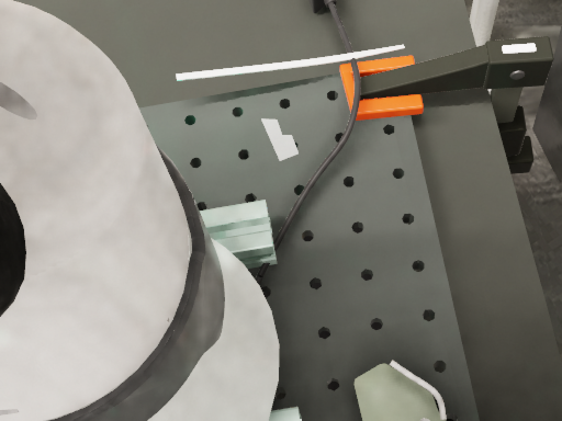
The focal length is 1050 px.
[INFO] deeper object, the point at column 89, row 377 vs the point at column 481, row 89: point at column 481, row 89
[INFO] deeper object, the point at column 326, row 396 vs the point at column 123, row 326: point at column 326, row 396
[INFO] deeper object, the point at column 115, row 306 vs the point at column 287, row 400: point at column 287, row 400
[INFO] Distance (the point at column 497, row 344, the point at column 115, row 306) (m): 0.270
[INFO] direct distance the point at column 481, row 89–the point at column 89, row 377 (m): 0.323
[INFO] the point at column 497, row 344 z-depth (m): 0.506
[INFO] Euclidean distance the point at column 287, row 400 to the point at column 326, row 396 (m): 0.019
